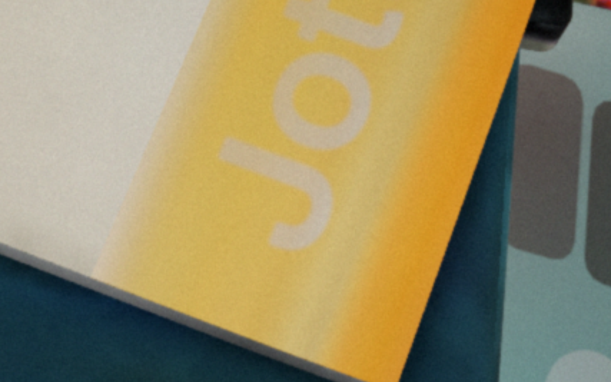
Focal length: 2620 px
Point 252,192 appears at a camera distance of 43 cm.
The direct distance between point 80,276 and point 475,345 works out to 7 cm.
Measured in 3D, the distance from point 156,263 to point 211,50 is 4 cm.
